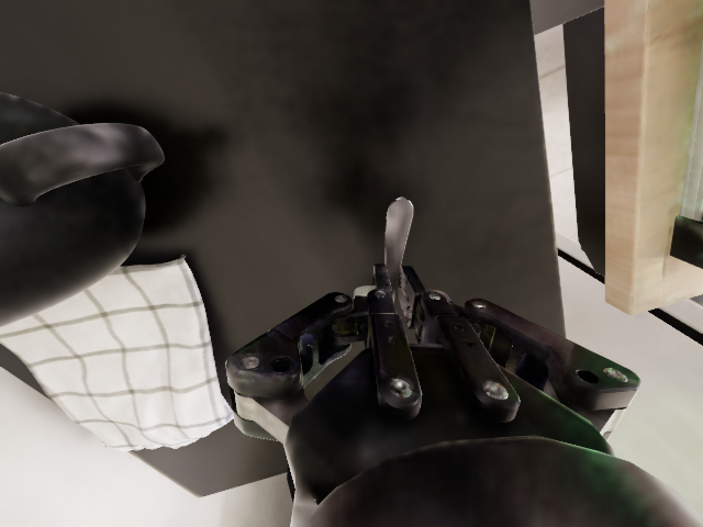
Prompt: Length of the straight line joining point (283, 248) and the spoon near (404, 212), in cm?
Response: 10.5 cm

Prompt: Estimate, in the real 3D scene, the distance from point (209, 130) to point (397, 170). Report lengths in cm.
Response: 12.4 cm

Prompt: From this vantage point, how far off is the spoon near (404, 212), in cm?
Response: 15.1 cm

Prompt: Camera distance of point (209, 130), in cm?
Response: 17.5 cm

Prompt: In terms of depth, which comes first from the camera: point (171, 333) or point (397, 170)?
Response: Point (397, 170)

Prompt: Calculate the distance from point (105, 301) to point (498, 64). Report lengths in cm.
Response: 32.0 cm

